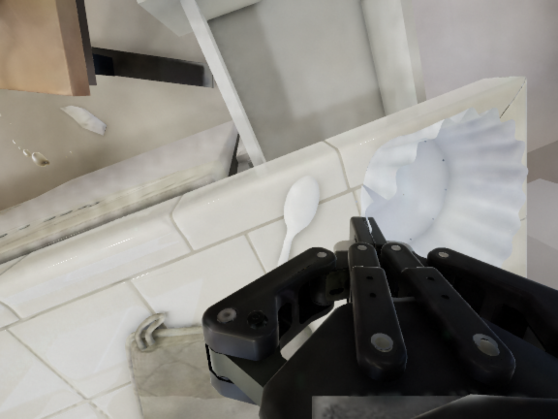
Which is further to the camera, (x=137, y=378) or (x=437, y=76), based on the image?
(x=437, y=76)

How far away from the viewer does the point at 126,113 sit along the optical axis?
1068mm

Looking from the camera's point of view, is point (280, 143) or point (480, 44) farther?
point (480, 44)

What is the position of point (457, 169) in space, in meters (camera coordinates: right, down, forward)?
(0.142, -0.032, 0.210)

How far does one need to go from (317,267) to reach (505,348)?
2.46 inches

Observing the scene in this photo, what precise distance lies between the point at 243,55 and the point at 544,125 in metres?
1.57

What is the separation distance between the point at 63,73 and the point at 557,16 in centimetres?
168.5

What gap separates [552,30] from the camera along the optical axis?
106.5 centimetres

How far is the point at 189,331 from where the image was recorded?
29.5 centimetres

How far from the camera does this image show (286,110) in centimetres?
40.7

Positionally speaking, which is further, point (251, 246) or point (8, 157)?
point (8, 157)

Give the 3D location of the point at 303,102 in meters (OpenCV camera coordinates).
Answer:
(0.038, -0.152, 0.405)

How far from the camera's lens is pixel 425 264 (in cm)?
11.6

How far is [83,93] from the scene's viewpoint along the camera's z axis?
0.946 feet

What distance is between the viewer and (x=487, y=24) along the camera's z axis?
1.04 metres

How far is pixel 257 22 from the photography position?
365mm

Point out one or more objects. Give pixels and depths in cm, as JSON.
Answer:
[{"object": "white spoon", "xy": [302, 200], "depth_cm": 25.1}]

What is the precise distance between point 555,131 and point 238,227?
1729 mm
